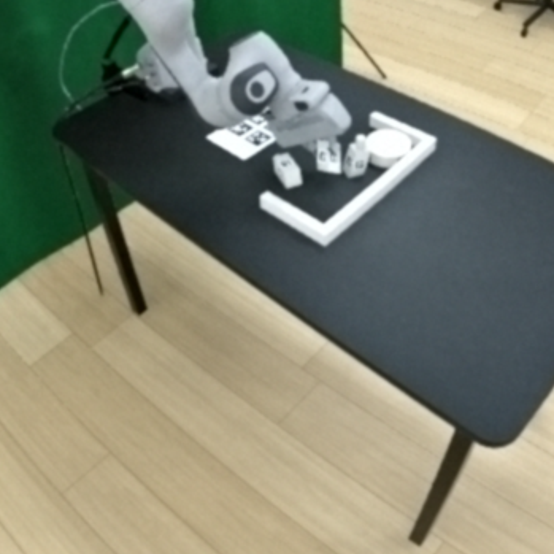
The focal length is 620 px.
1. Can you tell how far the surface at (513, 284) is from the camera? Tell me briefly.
107 centimetres.
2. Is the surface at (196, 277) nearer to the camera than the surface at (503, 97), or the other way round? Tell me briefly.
It looks like the surface at (196, 277) is nearer.
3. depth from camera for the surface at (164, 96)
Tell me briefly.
The camera is 153 centimetres from the surface at (164, 96).
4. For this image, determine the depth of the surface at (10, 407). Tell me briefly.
Looks like 180 centimetres.
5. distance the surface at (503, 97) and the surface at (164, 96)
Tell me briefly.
Around 187 centimetres.
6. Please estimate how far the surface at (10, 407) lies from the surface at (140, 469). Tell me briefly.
Roughly 48 centimetres in a straight line.
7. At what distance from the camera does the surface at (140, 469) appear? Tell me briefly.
Roughly 166 centimetres from the viewpoint.
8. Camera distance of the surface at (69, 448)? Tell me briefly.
It's 170 centimetres away.
